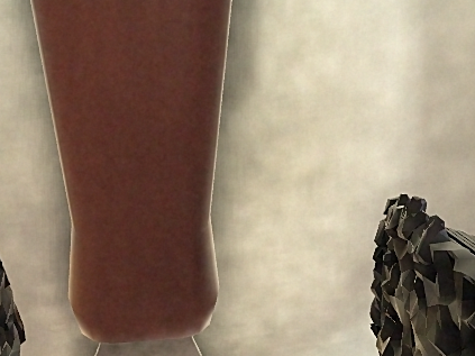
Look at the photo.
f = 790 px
After going 30 millimetres forward, am I still short of the scraper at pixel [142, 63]? Yes or no?
No.

In the image seen by the wrist camera, must the arm shift upward or downward to aim at the scraper?
Up.

Approach-axis distance from fingertips to the spot at pixel [224, 352], please.
About 37 millimetres.

How far forward along the approach axis does the spot at pixel [167, 344] sit relative to the gripper's fingertips?
About 28 millimetres.

To point the jaws dead-on at the spot at pixel [167, 344], how much should they move horizontally and vertically in the end effector's frame?
Left by 5 millimetres and down by 36 millimetres.

